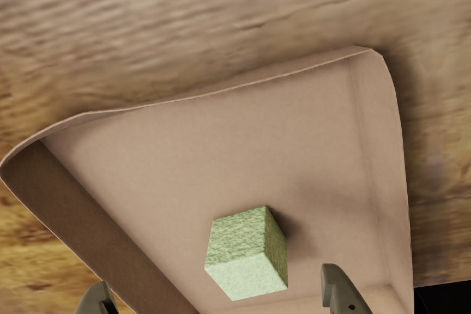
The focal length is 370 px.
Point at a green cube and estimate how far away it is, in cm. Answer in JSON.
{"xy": [244, 243], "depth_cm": 18.8}
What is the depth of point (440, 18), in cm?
14.3
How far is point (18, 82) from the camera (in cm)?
16.1
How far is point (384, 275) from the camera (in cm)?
24.7
